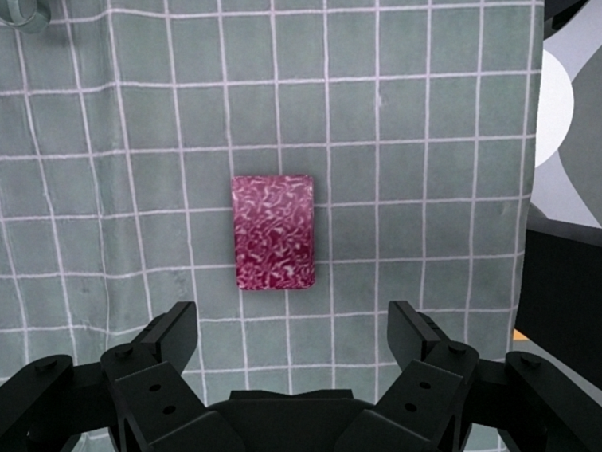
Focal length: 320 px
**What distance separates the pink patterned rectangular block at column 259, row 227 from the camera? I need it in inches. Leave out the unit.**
9.5

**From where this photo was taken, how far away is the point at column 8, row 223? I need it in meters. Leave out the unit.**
0.253

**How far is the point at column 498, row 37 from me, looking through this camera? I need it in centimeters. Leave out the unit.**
23.6

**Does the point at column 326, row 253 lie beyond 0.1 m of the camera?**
Yep.

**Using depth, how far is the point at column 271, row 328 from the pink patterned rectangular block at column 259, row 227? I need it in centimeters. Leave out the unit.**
9.1

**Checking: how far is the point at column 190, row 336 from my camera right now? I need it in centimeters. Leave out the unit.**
13.2

